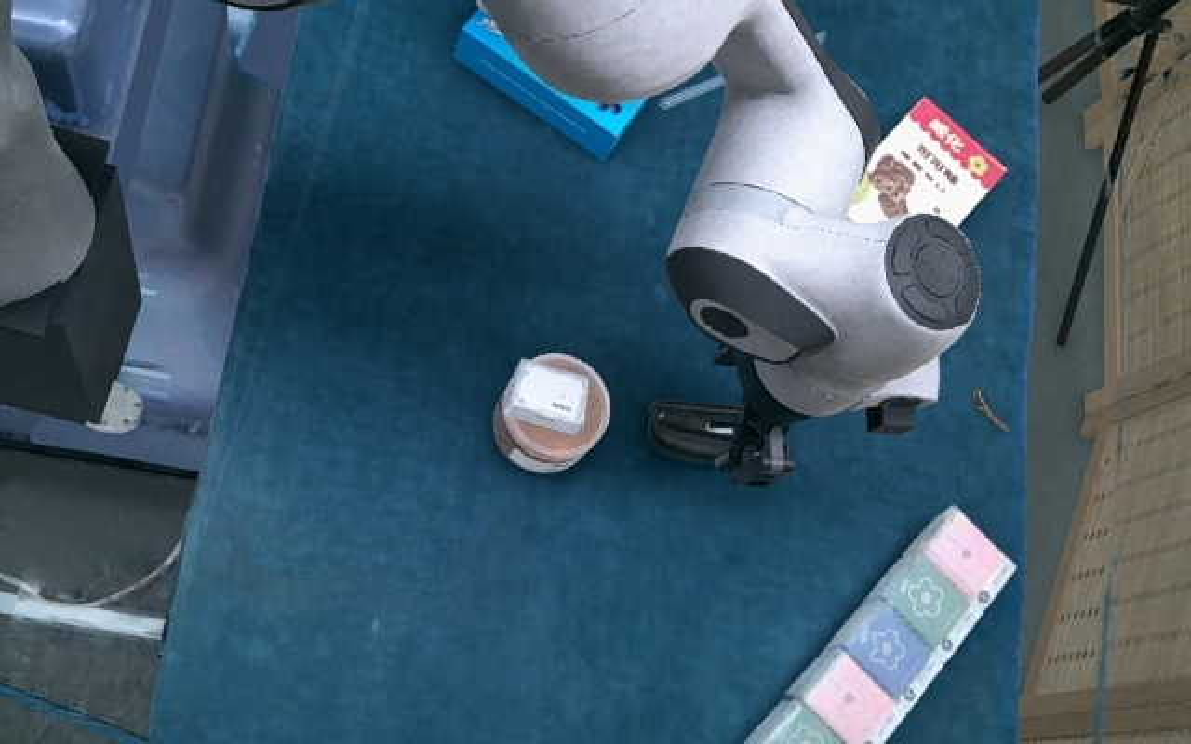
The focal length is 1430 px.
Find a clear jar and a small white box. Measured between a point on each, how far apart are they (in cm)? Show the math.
Clear jar: at (544, 465), depth ≈ 112.9 cm
Small white box: at (542, 395), depth ≈ 107.5 cm
Offset across the image ≈ 5.7 cm
Depth offset = 112.9 - 107.5 = 5.4 cm
Total distance = √(offset across the image² + depth offset²) = √(5.7² + 5.4²) = 7.9 cm
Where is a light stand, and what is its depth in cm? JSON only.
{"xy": [1149, 10], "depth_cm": 188.9}
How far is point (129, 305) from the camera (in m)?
1.391
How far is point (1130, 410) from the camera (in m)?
2.052
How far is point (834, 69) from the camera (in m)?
0.862
